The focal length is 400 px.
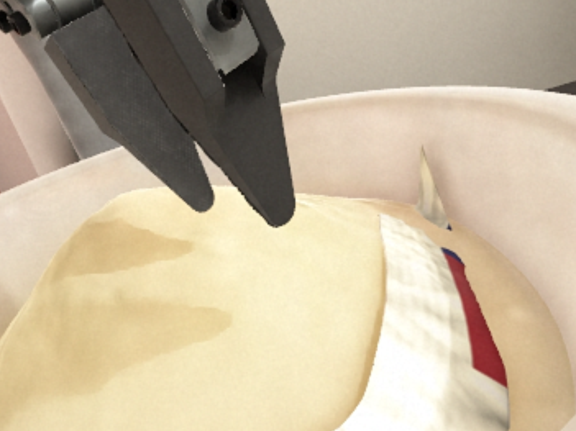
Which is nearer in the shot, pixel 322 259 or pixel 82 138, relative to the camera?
pixel 322 259

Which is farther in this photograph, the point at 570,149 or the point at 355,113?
the point at 355,113

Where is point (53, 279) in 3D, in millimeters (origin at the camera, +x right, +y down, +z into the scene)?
(-82, 22, 122)

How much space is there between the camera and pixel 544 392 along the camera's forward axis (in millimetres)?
106

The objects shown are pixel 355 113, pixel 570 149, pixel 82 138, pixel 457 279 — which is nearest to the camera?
pixel 570 149

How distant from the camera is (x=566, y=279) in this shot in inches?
4.76

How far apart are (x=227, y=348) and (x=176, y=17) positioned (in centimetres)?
8.0

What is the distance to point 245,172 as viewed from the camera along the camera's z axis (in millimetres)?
76

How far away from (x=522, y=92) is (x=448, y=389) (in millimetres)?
100

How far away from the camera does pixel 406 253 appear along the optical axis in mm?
146

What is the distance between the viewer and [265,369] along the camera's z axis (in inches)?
3.98

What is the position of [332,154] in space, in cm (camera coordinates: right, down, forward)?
(2.0, -3.4, 22.4)

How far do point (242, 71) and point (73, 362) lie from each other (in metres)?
0.094

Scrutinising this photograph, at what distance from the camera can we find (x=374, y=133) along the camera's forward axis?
0.204 meters

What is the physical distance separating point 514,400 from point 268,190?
7.7 cm

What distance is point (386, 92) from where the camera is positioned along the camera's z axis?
0.198 metres

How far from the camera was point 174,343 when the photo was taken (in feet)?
0.341

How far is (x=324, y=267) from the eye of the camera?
0.128m

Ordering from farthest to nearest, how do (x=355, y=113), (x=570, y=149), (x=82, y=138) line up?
(x=82, y=138), (x=355, y=113), (x=570, y=149)

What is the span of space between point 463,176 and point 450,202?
0.045ft

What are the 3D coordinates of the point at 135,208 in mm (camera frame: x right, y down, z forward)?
(-58, -3, 138)

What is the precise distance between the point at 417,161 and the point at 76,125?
1.270 ft
